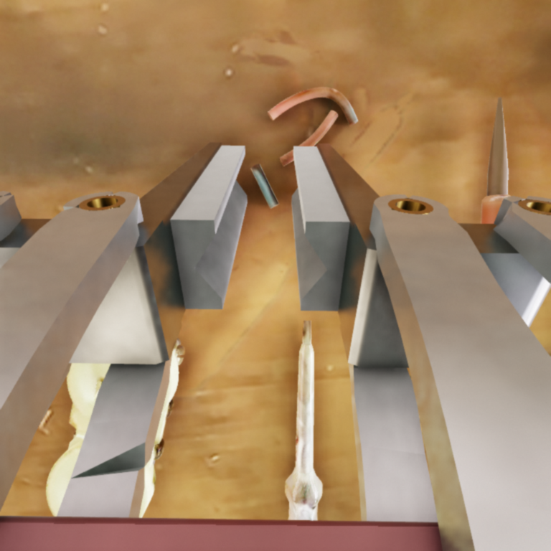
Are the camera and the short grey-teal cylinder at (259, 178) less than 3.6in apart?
no
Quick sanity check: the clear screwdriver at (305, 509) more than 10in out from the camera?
no
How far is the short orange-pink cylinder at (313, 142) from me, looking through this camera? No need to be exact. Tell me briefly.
5in.
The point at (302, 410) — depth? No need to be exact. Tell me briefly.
The depth is 5in.
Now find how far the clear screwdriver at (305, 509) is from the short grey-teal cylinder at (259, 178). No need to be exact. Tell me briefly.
Estimated: 5in.
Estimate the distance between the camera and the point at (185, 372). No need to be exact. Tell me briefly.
Maybe 5in.
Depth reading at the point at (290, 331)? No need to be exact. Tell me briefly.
5in from the camera.
